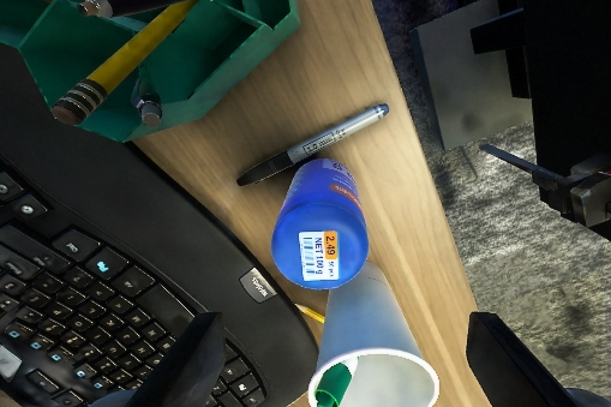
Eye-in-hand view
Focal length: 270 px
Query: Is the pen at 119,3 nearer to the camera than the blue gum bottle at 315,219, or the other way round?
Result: pen
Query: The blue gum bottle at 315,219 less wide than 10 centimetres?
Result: yes
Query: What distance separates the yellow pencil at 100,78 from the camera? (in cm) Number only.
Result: 9.4
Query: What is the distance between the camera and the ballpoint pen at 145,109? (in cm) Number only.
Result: 10.4
